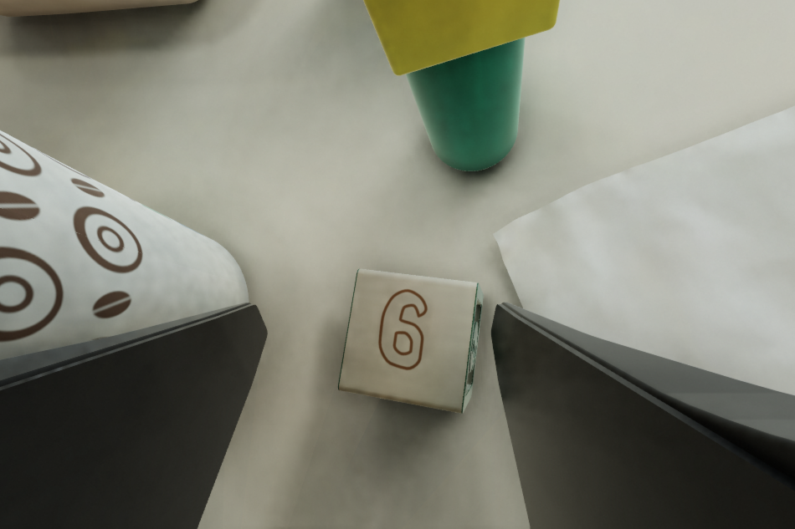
[INFO] the spot at (472, 250) from gripper fingertips: 4.3cm
[INFO] end effector to the spot at (225, 235) axial: 5.0cm
[INFO] fingertip-to-spot at (253, 159) lateral offset: 5.0cm to the left
